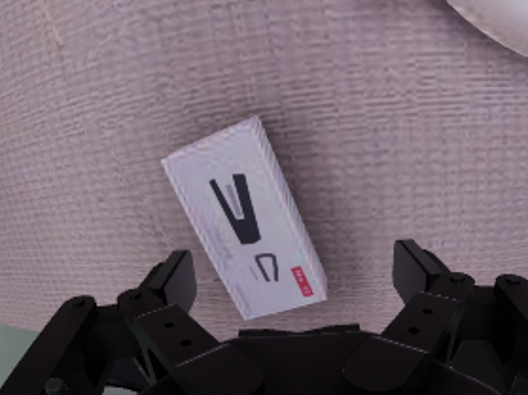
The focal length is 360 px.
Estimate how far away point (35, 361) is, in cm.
6.6
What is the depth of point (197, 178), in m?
0.21
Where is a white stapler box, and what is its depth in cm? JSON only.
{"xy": [267, 276], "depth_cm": 23.2}
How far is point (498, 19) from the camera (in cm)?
15.1
